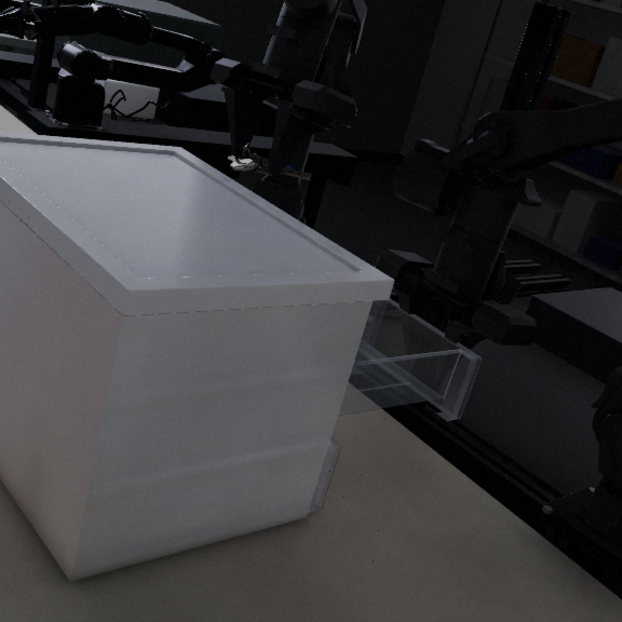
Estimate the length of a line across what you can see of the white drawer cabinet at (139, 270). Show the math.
Actual size ≈ 42.7 cm
Edge pixels: (48, 136), (306, 515)
Size in pixels = √((306 - 48)² + (515 - 136)²) = 458 px
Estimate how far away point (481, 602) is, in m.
0.761
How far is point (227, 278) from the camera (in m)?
0.638
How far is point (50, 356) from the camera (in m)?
0.658
